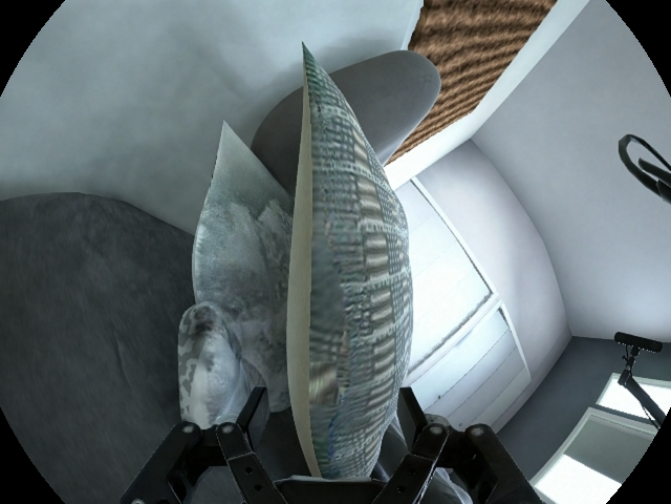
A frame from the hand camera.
checking depth order, the plaid pillow at pixel (x=353, y=345) or the surface at (x=366, y=11) nearer the camera?
(a) the surface at (x=366, y=11)
(b) the plaid pillow at pixel (x=353, y=345)

b

camera to the surface at (x=358, y=453) distance pls
(a) 0.321 m
(b) 0.178 m

b

What's the range from the camera to the surface at (x=86, y=370)?
(a) 0.329 m
(b) 0.094 m
(c) 0.176 m

b

